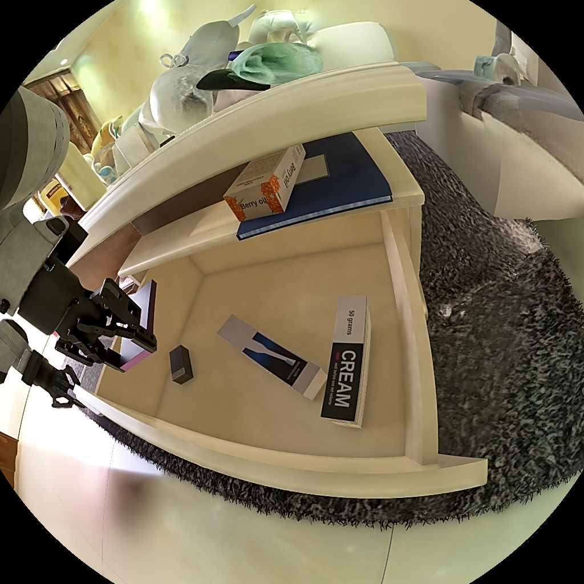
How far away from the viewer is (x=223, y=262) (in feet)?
1.869

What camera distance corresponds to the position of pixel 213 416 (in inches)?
14.02

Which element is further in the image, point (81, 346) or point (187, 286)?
point (187, 286)

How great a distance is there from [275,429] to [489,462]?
36.4 cm

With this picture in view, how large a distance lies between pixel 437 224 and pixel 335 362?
0.522m

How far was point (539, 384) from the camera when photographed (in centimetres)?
23.1

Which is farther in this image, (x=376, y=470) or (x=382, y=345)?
(x=382, y=345)

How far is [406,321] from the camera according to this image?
0.766ft

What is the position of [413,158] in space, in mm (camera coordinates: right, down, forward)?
(506, -553, 778)

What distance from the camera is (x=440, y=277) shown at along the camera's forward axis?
0.448 meters

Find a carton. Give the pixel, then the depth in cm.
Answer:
(273, 187), 22.7 cm

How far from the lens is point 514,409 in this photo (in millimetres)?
237

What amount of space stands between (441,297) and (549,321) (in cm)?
27.3

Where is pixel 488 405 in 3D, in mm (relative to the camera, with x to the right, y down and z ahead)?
(333, 192, 267)

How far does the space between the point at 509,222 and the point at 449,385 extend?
510 mm

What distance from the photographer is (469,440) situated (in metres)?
0.251

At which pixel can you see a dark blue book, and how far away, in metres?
(343, 158), 0.291 metres

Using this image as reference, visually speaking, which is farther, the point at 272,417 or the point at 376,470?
the point at 272,417

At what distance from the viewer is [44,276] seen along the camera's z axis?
5.07 inches
